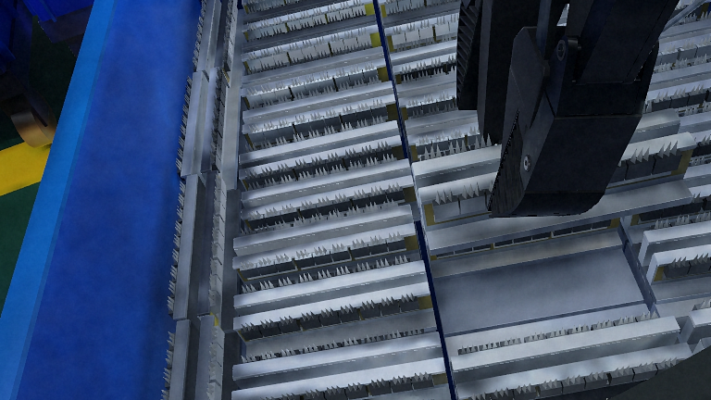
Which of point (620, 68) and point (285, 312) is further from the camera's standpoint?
point (285, 312)

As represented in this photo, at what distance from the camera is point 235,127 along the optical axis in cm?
49.5

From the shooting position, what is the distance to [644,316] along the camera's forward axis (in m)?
0.314

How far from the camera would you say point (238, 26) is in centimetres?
58.1

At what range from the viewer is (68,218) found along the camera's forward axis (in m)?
0.299

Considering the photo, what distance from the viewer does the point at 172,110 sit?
46.4cm

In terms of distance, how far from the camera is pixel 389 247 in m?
0.378

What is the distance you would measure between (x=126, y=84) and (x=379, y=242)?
0.603 feet

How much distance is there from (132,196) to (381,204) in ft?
0.498

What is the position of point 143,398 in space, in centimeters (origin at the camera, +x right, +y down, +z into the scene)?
(-11.2, 10.4, 33.5)

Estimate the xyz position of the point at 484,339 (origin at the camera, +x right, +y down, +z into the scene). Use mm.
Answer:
(72, 78, 355)

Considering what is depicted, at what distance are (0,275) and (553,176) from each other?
2.565 feet

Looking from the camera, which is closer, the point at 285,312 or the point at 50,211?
the point at 50,211

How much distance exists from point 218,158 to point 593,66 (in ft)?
1.078

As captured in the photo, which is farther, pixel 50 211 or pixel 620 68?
pixel 50 211

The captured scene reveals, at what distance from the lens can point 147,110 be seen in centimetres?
41.8

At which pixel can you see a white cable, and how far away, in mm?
(668, 26), 325 mm

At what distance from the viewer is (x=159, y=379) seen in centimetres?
35.8
